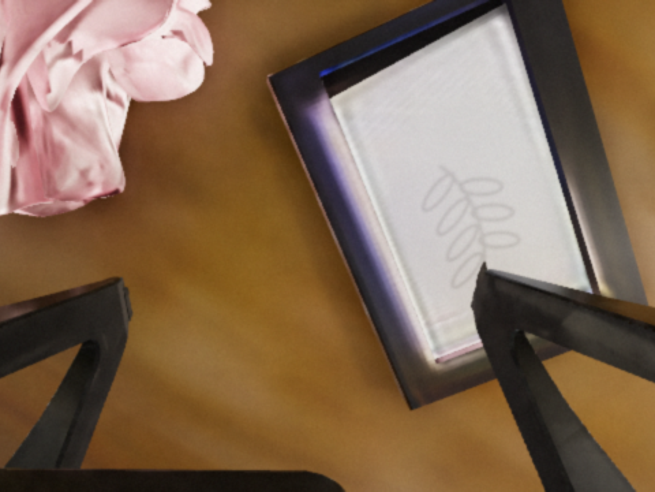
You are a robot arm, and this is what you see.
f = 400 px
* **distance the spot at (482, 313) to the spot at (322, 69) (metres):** 0.103
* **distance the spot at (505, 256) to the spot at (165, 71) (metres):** 0.149
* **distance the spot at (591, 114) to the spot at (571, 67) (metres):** 0.019
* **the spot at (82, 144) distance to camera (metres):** 0.146
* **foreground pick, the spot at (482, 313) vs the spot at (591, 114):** spot at (482, 313)
